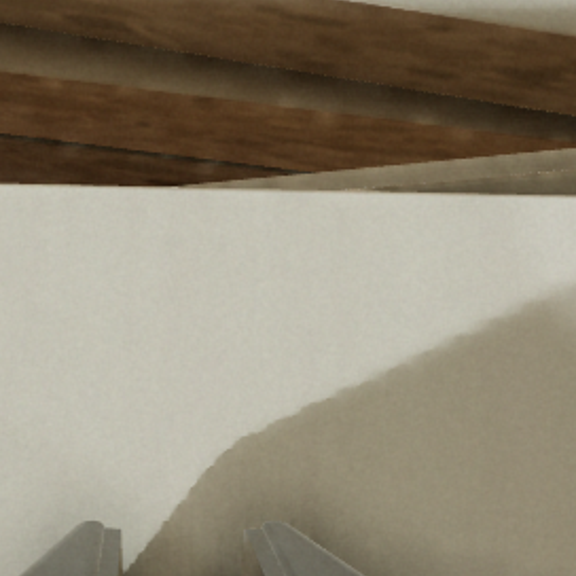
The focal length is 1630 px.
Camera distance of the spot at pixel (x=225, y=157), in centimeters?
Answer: Approximately 22.3 centimeters
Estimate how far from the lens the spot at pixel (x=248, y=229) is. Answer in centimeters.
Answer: Approximately 11.6 centimeters
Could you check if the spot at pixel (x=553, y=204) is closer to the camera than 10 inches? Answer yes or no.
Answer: Yes
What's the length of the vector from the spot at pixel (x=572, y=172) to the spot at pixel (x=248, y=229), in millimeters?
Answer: Approximately 35 millimeters
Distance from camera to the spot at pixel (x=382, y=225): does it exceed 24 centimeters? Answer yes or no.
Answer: No
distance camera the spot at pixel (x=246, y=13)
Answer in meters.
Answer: Approximately 0.196 meters
